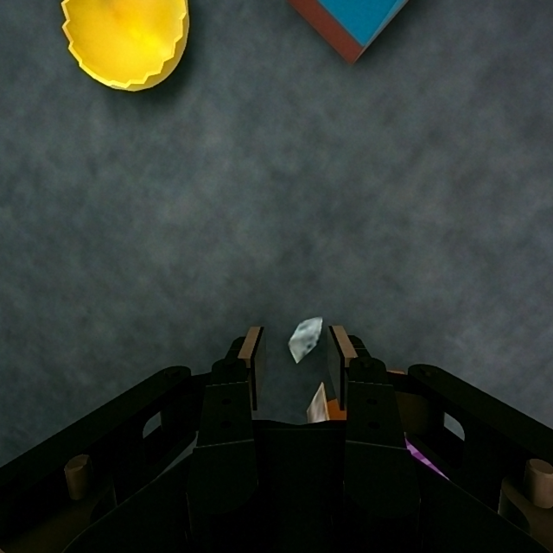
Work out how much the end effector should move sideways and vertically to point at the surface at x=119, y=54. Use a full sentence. The in-plane displacement between the gripper axis and the surface at x=119, y=54 amounts to 3.1 in to the left and 5.2 in up.
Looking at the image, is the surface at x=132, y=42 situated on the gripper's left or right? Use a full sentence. For alignment with the surface at x=132, y=42, the direction of travel is left.
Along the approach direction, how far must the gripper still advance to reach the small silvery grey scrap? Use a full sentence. In the pointing direction, the distance still to close between the jaws and the small silvery grey scrap is 0.4 in.
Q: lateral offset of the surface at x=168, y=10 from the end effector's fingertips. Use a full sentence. Measured sideways from the fingers, the position of the surface at x=168, y=10 is 2.2 in to the left.
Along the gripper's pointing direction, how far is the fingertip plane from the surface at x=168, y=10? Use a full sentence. For the fingertips to be even with the surface at x=168, y=10, the arm must advance 0.3 in.
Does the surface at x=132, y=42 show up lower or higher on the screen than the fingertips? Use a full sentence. In the 2D image, the surface at x=132, y=42 appears higher than the fingertips.
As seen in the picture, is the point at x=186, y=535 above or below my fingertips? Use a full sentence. The point at x=186, y=535 appears below the fingertips in the picture.
